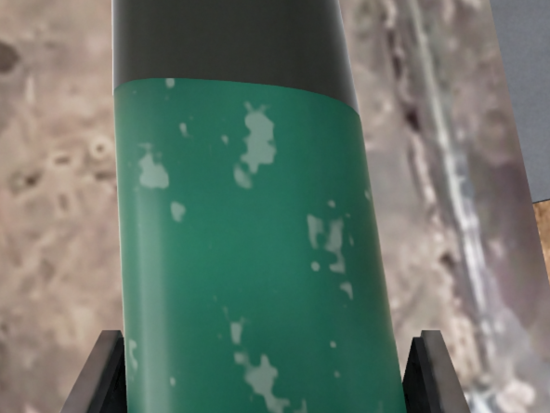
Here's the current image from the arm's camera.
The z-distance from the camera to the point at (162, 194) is 8.8 cm.
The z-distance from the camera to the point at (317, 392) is 7.9 cm.
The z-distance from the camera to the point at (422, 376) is 9.3 cm.
